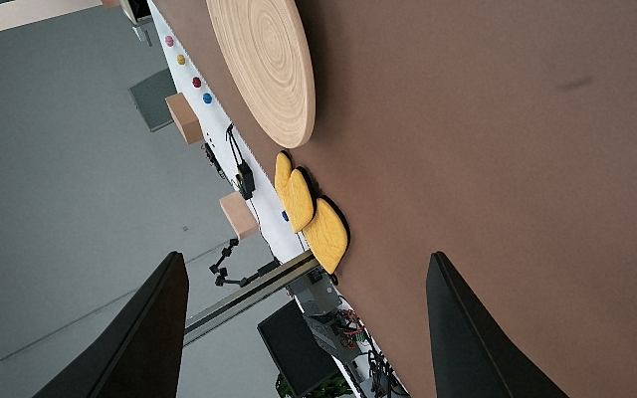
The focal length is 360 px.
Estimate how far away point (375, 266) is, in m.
0.590
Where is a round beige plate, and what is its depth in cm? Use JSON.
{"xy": [278, 91], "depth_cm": 56.0}
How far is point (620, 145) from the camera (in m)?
0.204
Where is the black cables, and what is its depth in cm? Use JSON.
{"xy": [389, 375], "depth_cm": 75.7}
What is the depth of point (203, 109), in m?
1.369
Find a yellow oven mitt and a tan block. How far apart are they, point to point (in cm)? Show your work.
Yellow oven mitt: pixel (300, 182), depth ≈ 64.7 cm
Tan block: pixel (239, 221), depth ≈ 146.9 cm
Difference in the image plane ≈ 31.5 cm
Depth difference = 146.9 - 64.7 = 82.2 cm
Distance = √(difference in the image plane² + depth difference²) = √(31.5² + 82.2²) = 88.0 cm
